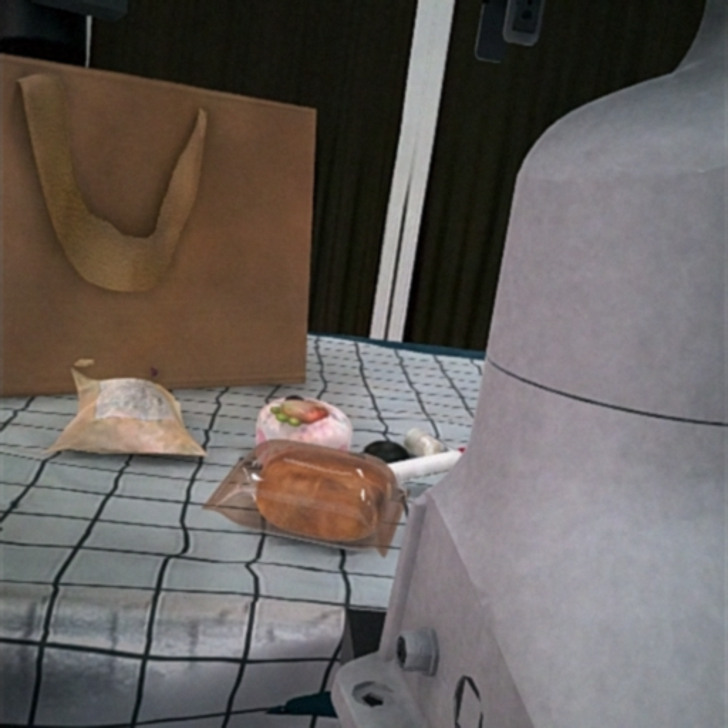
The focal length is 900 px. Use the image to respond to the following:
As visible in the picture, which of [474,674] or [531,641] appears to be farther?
[474,674]

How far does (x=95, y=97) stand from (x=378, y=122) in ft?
2.238

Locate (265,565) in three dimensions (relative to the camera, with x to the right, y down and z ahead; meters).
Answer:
(-0.054, 0.111, 0.493)

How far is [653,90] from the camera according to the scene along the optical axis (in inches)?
11.37

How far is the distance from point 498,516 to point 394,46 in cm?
112.7

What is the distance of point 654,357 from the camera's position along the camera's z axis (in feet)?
0.901

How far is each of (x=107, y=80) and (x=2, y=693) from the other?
0.471 metres

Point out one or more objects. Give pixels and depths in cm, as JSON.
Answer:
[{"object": "packaged baked food", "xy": [268, 498], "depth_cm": 51.0}]

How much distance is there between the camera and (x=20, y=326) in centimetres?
70.7

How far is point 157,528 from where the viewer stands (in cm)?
52.0

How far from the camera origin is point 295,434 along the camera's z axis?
610mm

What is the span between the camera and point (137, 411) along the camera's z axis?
0.623 meters

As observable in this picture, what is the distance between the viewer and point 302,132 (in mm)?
846

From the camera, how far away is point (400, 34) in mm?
1299

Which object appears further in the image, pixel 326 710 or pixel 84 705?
pixel 326 710

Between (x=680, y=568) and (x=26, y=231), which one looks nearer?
(x=680, y=568)

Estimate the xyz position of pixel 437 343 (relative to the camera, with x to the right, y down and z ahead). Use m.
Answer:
(0.118, -0.033, 1.441)

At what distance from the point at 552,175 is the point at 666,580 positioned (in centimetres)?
13.1
